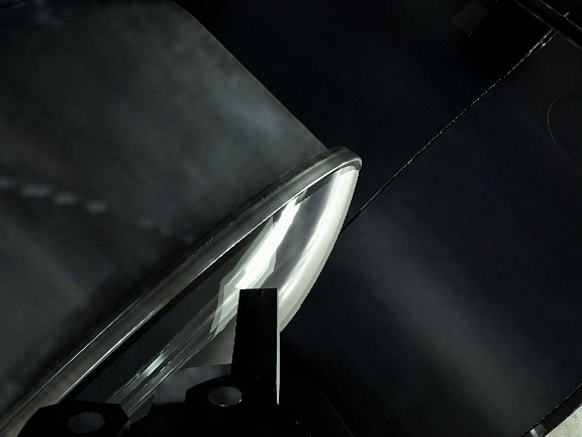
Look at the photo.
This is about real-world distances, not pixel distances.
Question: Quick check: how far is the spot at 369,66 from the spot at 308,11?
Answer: roughly 0.039 metres

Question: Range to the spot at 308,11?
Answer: About 0.402 metres.

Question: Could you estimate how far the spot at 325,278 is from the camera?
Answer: Around 0.417 metres.

